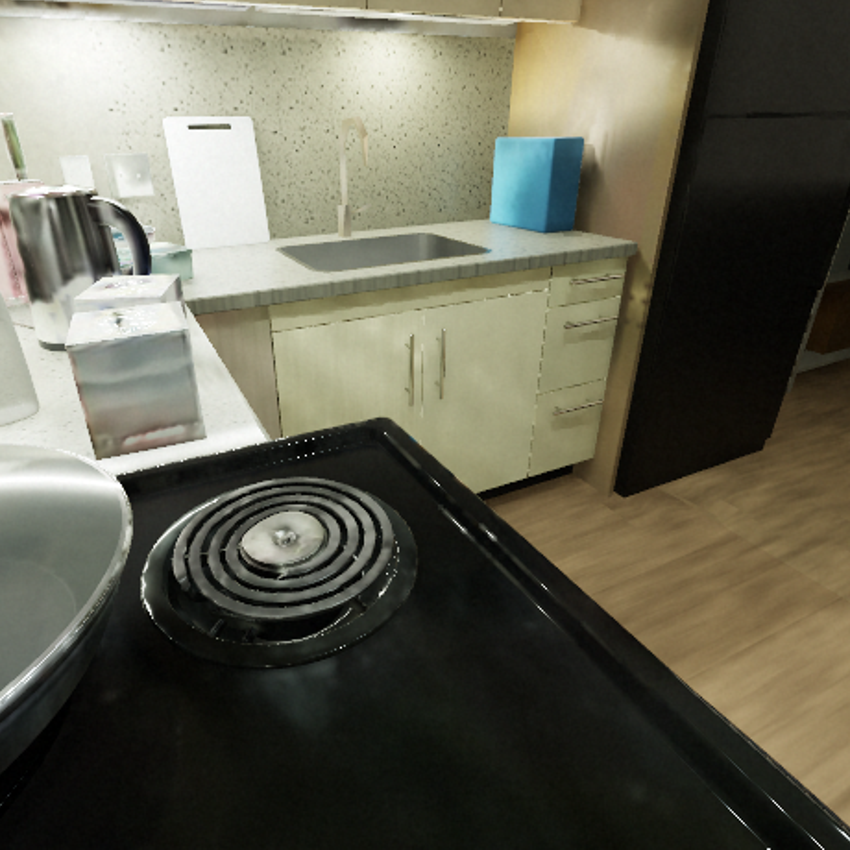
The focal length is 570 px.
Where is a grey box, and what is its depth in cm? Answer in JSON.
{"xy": [130, 376], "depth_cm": 58.8}
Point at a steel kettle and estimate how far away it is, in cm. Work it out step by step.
Location: (76, 255)
Endpoints: (22, 275), (149, 246)
Size in pixels = √((149 − 22)² + (275 − 246)²) = 130 px
Actual size ≈ 19.6 cm
Depth = focal length × actual size ÷ size in pixels = 570 × 19.6 ÷ 130 = 85.9 cm
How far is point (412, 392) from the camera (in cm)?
153.2
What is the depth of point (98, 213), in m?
0.877
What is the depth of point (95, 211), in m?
0.876
